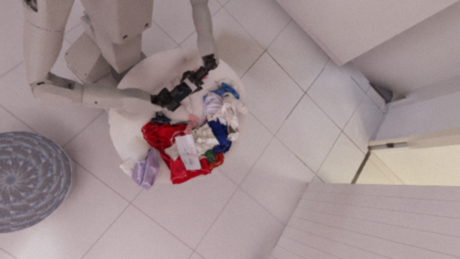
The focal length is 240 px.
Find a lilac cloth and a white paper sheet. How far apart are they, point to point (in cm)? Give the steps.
Lilac cloth: pixel (145, 169), depth ≈ 128.8 cm
White paper sheet: pixel (189, 146), depth ≈ 141.7 cm
Gap across the image ≈ 24.7 cm
Depth gap = 141.7 - 128.8 = 12.9 cm
Total distance = sqrt(gap across the image^2 + depth gap^2) = sqrt(24.7^2 + 12.9^2) = 27.9 cm
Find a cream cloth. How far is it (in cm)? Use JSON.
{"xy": [232, 123], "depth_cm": 149.4}
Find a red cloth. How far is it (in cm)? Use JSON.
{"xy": [163, 138], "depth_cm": 140.7}
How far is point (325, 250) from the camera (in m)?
1.77
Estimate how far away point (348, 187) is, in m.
2.04
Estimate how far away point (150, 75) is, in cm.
147.9
